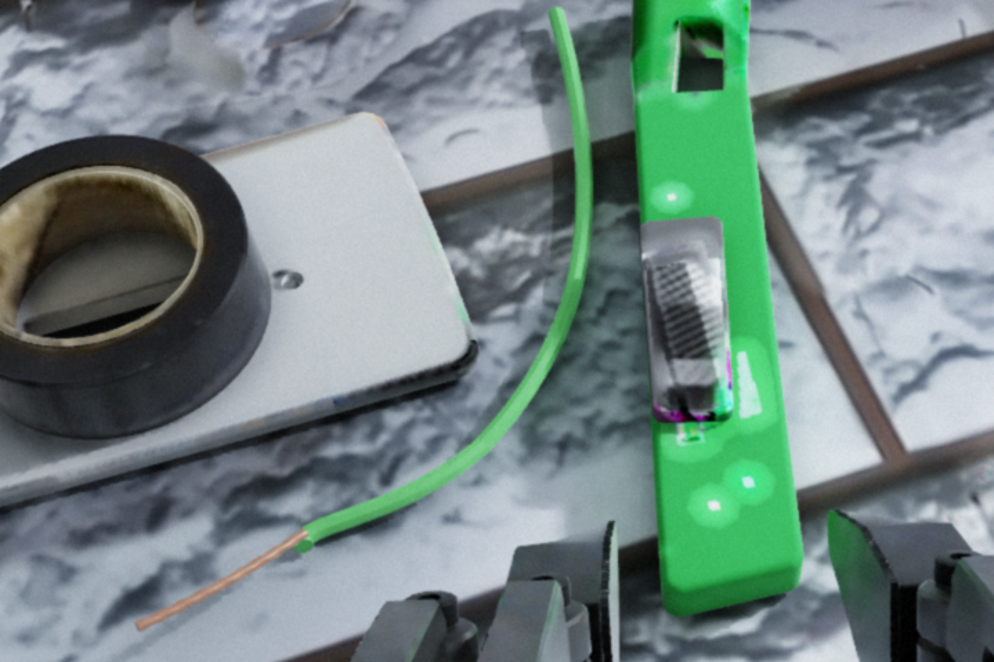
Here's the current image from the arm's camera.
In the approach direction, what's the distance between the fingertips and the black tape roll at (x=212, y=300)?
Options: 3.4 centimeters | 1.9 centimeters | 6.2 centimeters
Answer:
3.4 centimeters
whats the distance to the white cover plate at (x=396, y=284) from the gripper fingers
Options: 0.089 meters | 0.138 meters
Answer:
0.089 meters
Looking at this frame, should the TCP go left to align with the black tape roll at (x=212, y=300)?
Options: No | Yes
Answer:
Yes
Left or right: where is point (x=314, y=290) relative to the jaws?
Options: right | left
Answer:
left
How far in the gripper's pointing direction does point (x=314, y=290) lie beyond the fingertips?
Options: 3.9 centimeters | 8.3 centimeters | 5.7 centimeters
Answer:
5.7 centimeters
